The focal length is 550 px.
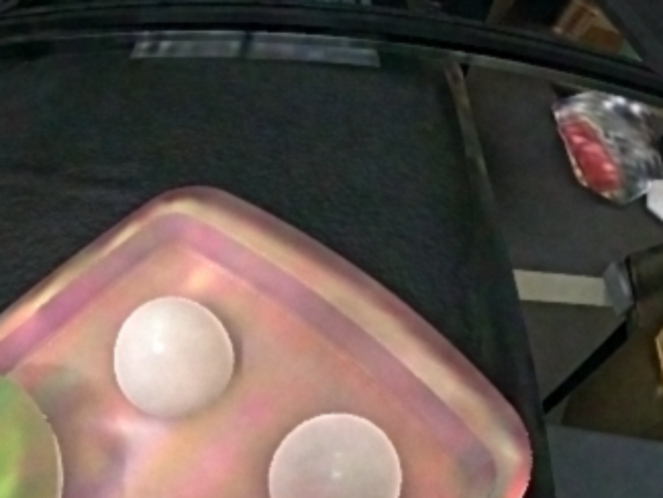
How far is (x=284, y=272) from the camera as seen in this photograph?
168 mm

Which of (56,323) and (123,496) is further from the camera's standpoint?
(56,323)

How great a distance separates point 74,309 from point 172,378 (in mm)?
48

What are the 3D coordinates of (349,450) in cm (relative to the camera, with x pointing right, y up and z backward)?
(0.5, -4.6, -12.1)

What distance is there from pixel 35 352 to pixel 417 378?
11.6cm

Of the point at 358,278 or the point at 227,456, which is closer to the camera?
the point at 227,456

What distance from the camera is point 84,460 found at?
0.134 m

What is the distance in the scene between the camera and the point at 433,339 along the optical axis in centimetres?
15.8

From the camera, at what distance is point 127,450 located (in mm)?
137

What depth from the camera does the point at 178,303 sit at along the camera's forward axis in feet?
0.479

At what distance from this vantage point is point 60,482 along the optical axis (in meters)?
0.110

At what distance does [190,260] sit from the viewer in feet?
0.586

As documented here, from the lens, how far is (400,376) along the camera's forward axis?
0.154 m

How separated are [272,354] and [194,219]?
0.052 meters

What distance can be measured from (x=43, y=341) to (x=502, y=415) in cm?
14.0

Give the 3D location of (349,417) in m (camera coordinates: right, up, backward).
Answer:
(0.005, -0.042, -0.134)
